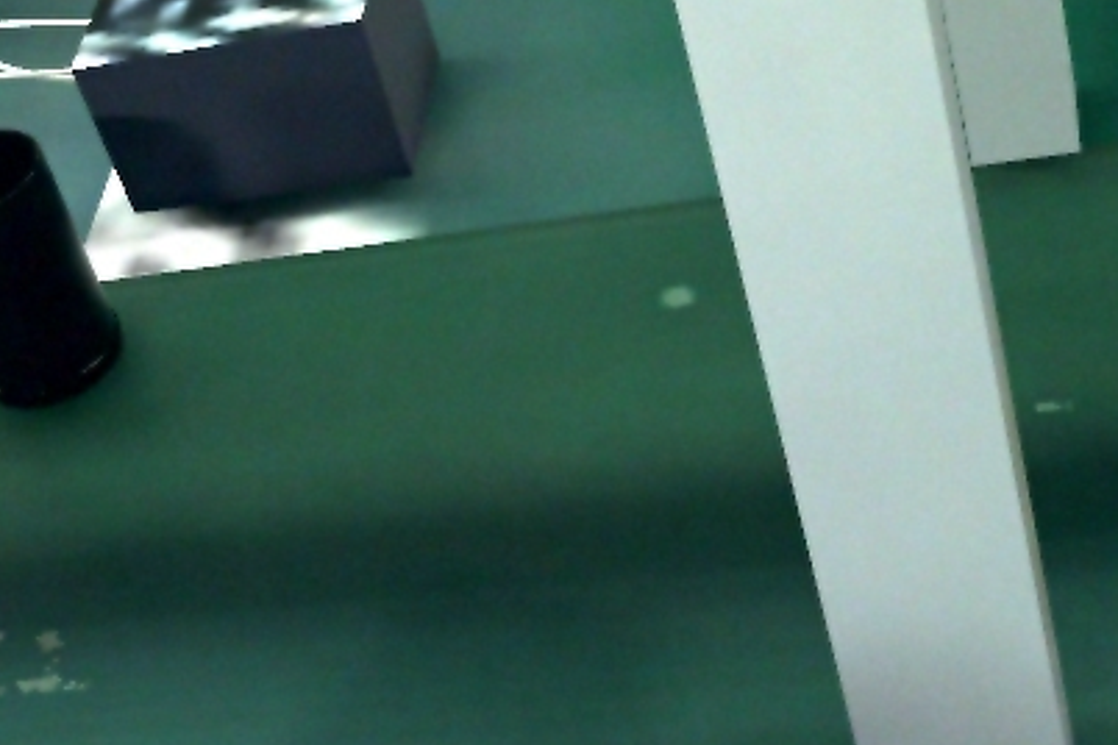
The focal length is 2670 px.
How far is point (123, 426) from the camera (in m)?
1.066
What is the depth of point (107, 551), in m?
1.009
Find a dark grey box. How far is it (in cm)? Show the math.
Location: (282, 82)
Edge pixels: (83, 98), (433, 34)
Size in pixels = sqrt((433 - 83)^2 + (98 - 34)^2) = 356 px
Physical size: about 16.1 cm
Depth = focal length * physical size / size in pixels = 2670 * 16.1 / 356 = 120.8 cm
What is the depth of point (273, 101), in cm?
112.7
